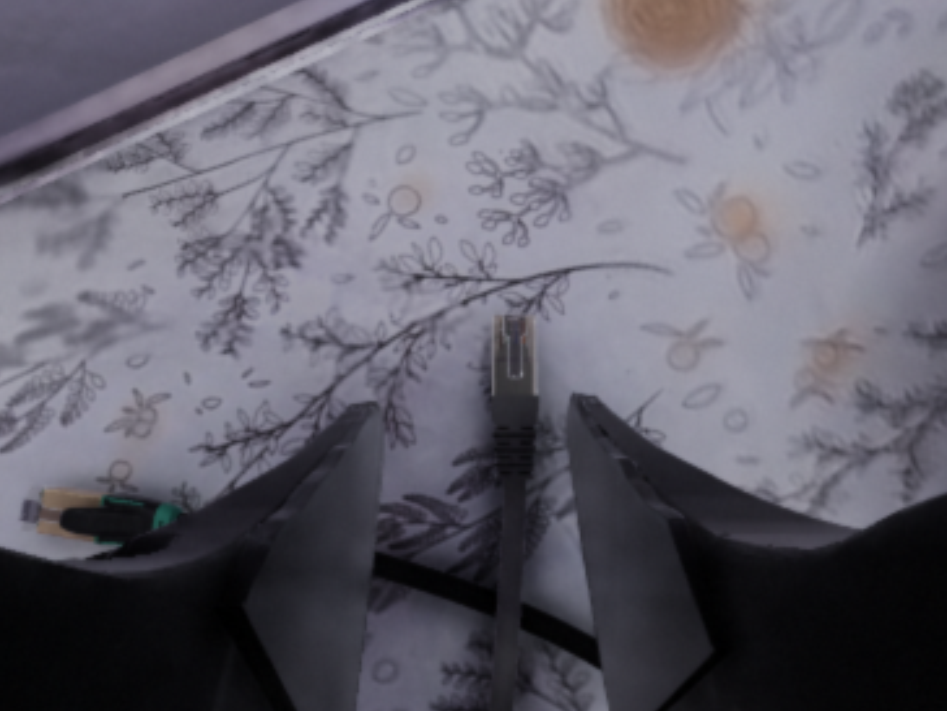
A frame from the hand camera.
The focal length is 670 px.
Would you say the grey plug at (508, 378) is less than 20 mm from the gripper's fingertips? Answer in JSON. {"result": false}
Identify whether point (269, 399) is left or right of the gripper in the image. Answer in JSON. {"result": "left"}
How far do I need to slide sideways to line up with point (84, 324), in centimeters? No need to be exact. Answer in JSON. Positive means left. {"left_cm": 11}
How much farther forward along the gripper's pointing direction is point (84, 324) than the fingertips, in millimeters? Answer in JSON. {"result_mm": 44}
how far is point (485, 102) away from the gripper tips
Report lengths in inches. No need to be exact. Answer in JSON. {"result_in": 4}
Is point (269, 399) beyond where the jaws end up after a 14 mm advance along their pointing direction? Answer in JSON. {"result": true}
